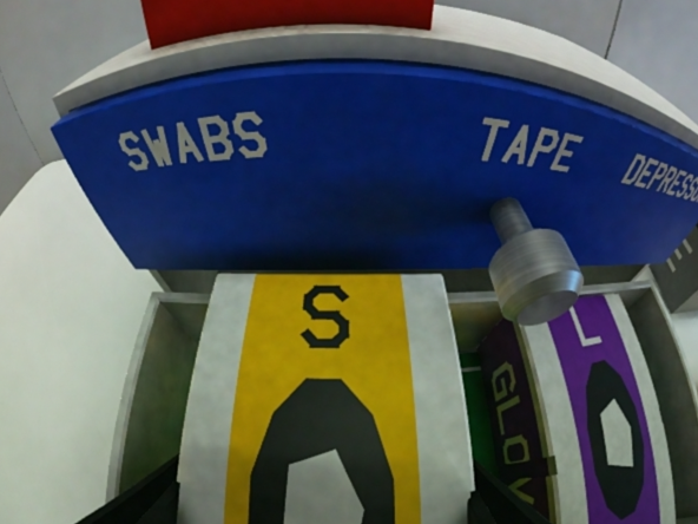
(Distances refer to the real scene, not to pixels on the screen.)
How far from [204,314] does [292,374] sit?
6.1 centimetres

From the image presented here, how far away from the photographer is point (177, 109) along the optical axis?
55 millimetres

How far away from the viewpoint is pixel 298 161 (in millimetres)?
68

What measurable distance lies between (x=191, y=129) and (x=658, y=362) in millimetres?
220

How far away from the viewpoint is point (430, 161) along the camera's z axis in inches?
2.71

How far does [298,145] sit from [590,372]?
12.6 cm

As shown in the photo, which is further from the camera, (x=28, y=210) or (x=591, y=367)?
(x=28, y=210)

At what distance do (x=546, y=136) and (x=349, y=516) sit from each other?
0.319ft

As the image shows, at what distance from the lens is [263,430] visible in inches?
2.37

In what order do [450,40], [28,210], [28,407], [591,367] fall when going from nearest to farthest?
1. [450,40]
2. [591,367]
3. [28,407]
4. [28,210]

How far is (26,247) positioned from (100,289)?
17.3 cm

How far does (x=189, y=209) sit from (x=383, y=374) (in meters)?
0.068

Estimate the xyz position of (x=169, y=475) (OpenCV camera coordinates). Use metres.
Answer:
(-0.046, 0.055, 0.057)

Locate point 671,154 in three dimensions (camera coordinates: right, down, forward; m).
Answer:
(0.108, -0.035, 0.057)

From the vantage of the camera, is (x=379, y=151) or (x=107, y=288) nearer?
(x=379, y=151)

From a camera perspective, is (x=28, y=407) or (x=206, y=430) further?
(x=28, y=407)

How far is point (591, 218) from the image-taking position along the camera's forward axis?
0.083 m

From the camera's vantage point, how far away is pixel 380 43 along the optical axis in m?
0.053

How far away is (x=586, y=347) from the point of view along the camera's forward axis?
0.094 m

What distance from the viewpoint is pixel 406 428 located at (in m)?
0.061

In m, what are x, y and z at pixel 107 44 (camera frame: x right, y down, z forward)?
(-0.269, -0.243, 0.207)

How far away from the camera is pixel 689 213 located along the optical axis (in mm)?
76

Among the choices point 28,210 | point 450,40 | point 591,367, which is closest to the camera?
point 450,40
